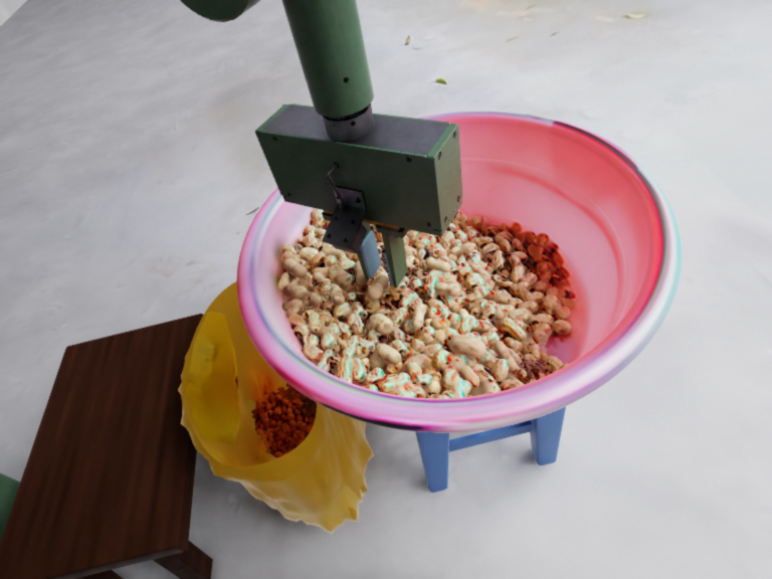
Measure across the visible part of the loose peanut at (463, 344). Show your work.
Physical size ≈ 3.3 cm
Edges: (449, 341), (485, 350)
Size in pixels = √((485 − 449)² + (350 − 341)²) = 37 px
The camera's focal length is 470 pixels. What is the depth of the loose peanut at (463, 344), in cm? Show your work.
Distance = focal length × physical size / size in pixels = 470 × 3.3 / 37 = 41.9 cm
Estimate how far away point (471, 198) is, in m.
0.614
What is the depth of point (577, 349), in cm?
48.4
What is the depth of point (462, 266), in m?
0.532
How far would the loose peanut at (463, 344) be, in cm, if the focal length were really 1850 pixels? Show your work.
Distance = focal length × physical size / size in pixels = 1850 × 3.3 / 37 = 165.0 cm
